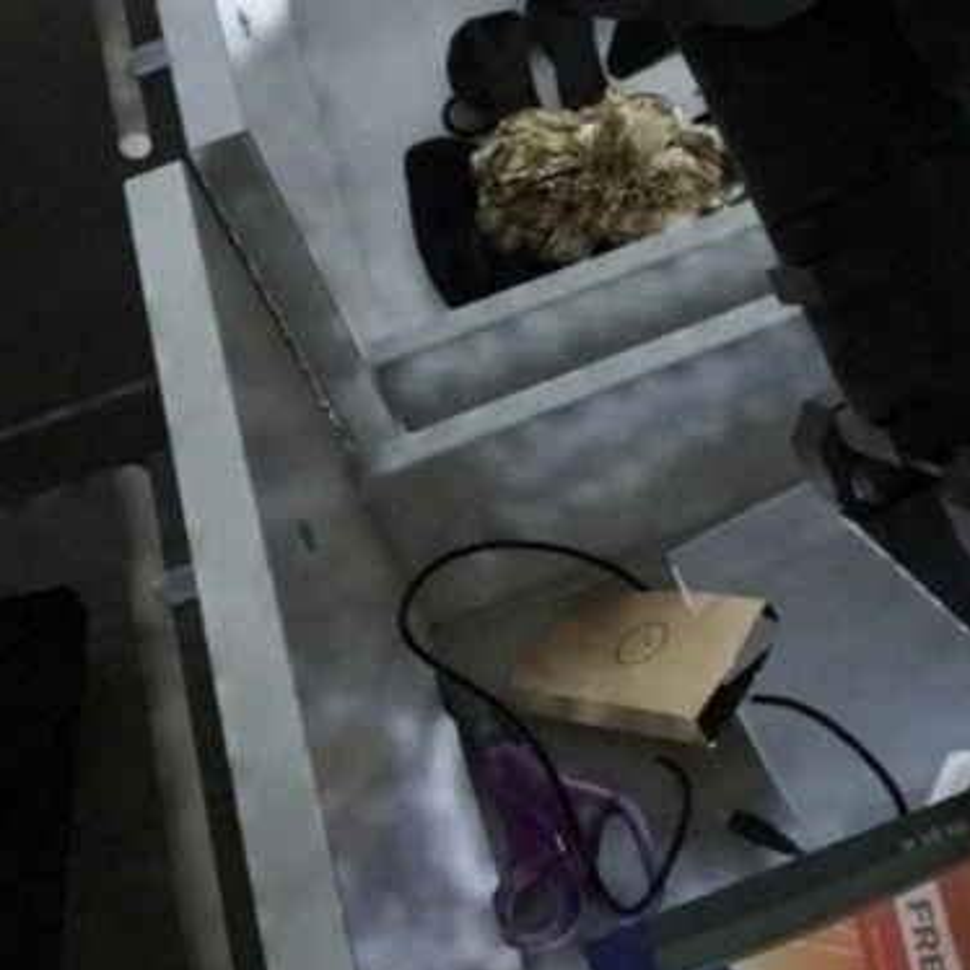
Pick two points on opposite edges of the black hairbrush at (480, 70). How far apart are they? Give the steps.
Physical span ≈ 3.8 cm
Endpoints: (446, 77), (531, 61)
Span in the image = sqrt((531 - 446)^2 + (77 - 61)^2) = 86 px
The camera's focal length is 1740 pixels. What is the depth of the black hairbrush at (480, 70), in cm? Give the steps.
Depth = focal length * physical span / span in the image = 1740 * 3.8 / 86 = 76.9 cm
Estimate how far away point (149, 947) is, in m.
1.299
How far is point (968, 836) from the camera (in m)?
0.465
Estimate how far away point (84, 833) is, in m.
1.367
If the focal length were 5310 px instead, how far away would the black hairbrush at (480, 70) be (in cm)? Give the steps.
Depth = focal length * physical span / span in the image = 5310 * 3.8 / 86 = 234.6 cm
